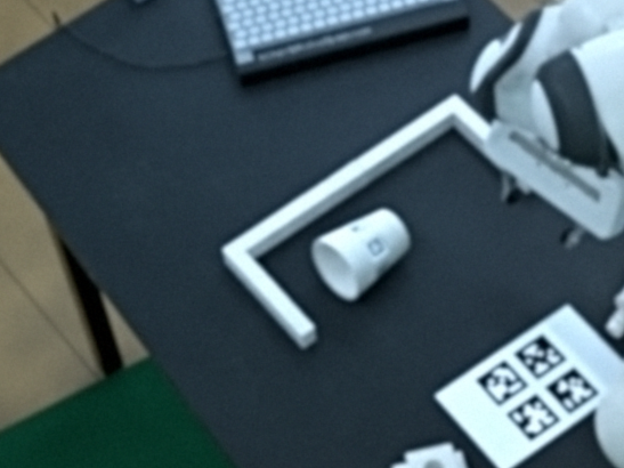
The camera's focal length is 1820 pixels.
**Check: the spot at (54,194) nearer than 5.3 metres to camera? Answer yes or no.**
Yes.

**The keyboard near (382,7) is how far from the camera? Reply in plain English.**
From the lens, the keyboard near (382,7) is about 2.55 metres away.

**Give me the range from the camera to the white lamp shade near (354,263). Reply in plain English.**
Relative to the camera, the white lamp shade near (354,263) sits at a depth of 2.26 metres.

